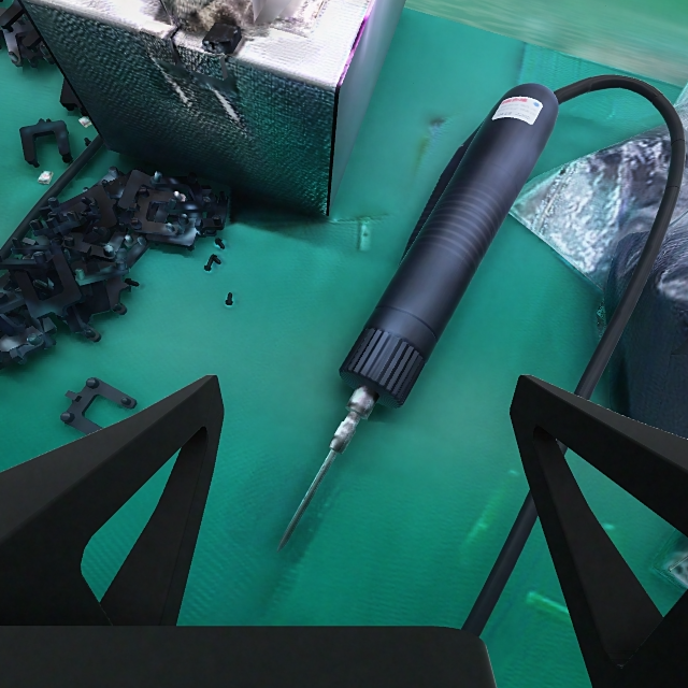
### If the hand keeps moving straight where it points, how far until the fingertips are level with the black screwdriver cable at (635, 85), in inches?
About 7.4 inches, forward only.

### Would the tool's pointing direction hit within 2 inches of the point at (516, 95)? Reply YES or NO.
NO

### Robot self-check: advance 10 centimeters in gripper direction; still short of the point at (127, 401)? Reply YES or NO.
NO

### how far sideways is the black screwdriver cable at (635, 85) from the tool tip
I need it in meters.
Probably 0.159 meters right.

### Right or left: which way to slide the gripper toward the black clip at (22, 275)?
Going by the photo, left.

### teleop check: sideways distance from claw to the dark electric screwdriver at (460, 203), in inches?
My estimate is 1.9 inches right.

